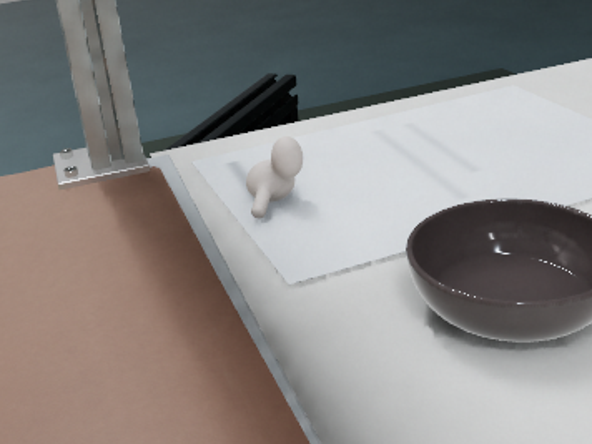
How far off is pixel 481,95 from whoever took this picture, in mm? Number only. 735
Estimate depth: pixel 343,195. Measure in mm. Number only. 584
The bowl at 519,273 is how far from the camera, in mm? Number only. 471
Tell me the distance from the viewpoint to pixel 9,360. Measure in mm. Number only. 426
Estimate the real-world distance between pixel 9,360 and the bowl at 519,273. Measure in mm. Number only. 278
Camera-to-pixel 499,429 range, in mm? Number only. 371
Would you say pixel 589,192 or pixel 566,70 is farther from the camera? pixel 566,70
